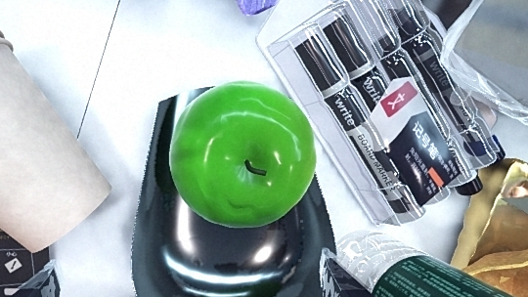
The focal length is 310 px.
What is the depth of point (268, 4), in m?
0.18
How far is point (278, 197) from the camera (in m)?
0.15
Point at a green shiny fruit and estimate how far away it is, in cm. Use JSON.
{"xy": [268, 140], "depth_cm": 14.9}
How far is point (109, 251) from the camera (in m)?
0.21
